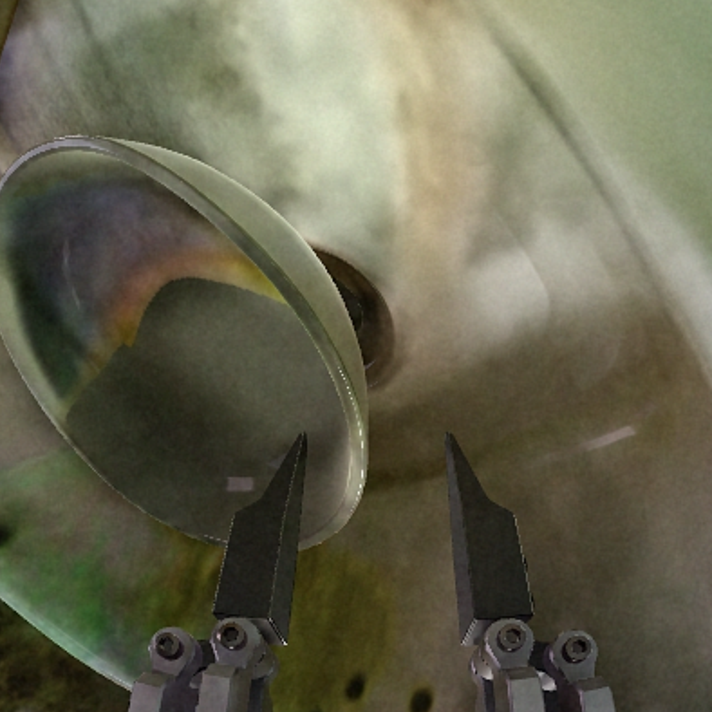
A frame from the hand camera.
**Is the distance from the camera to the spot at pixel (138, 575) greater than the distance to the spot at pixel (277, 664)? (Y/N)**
Y

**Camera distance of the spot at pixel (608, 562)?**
13.4 centimeters

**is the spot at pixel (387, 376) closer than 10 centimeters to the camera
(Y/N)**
N

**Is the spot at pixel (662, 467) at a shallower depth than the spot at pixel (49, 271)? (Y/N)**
Y

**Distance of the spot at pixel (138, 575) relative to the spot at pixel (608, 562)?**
22.7 centimeters

